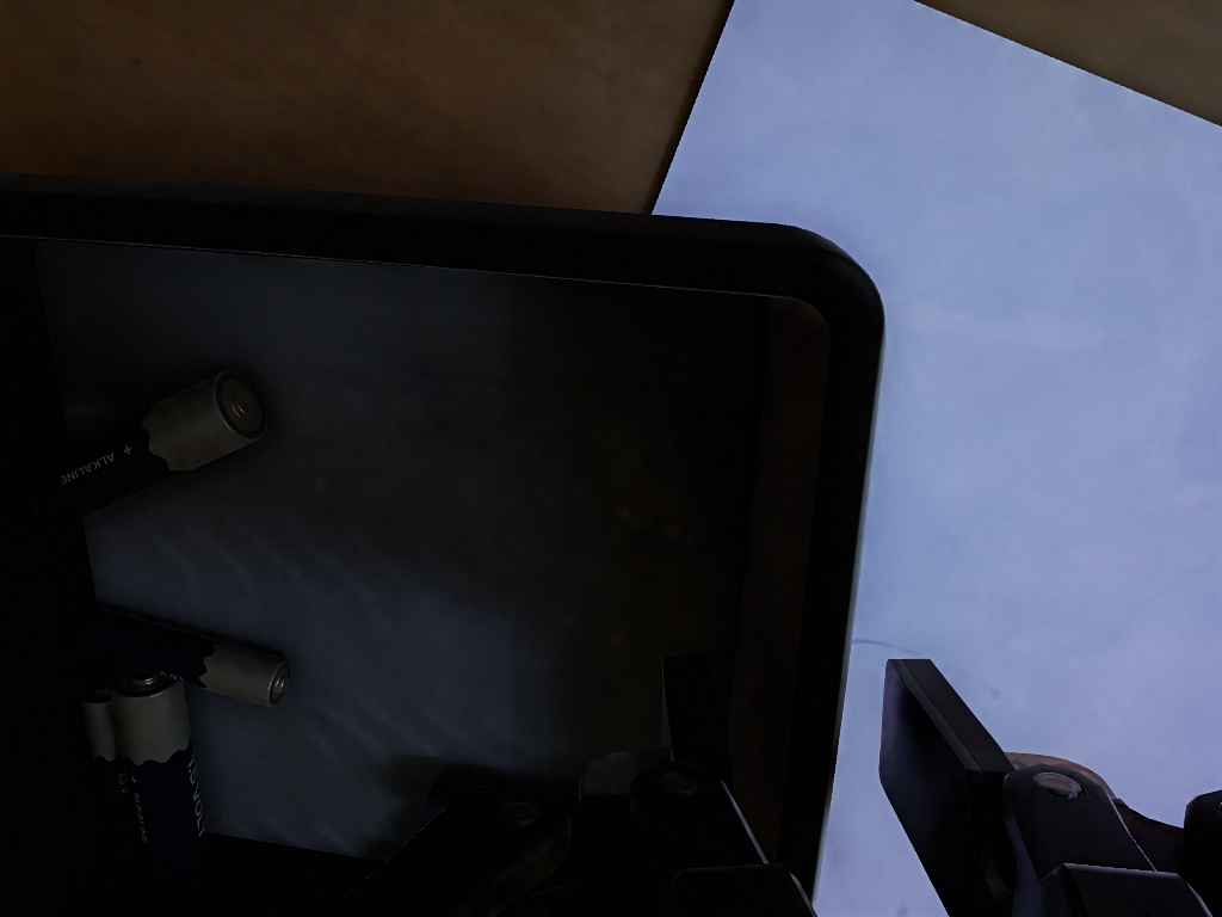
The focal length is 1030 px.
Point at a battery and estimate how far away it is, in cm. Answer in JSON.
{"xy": [119, 473], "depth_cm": 19.3}
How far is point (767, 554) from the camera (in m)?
0.17
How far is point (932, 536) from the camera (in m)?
0.19
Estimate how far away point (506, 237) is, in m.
0.13
